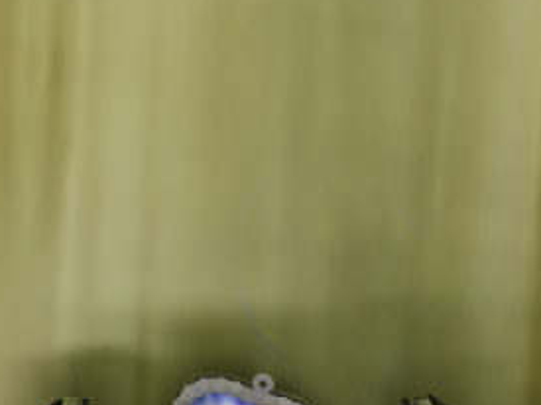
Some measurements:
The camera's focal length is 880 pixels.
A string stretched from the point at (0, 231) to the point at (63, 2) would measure 5 cm.
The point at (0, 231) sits 18 cm from the camera.
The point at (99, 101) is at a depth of 18 cm.
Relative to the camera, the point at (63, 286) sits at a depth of 18 cm.
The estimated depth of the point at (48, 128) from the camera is 18 cm.
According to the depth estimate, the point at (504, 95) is 19 cm from the camera.
